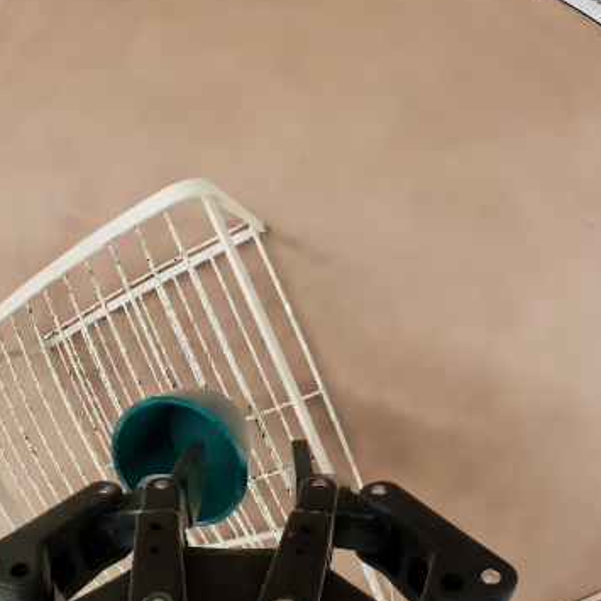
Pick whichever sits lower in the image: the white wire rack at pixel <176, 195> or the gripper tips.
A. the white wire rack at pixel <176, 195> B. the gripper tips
B.
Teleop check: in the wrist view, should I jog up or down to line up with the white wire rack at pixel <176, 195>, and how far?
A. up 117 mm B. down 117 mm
A.
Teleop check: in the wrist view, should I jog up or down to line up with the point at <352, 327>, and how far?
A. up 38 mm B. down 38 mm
A.
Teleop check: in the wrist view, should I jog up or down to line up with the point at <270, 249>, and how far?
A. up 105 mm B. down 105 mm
A.
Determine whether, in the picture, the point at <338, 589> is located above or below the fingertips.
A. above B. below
B.
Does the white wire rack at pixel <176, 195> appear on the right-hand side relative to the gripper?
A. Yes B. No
B.
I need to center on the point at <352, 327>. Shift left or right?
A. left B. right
B.
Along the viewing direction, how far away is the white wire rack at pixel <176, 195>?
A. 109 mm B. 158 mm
B.
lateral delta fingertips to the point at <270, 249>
Right 9 mm
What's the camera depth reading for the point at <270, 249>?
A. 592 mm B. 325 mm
B.
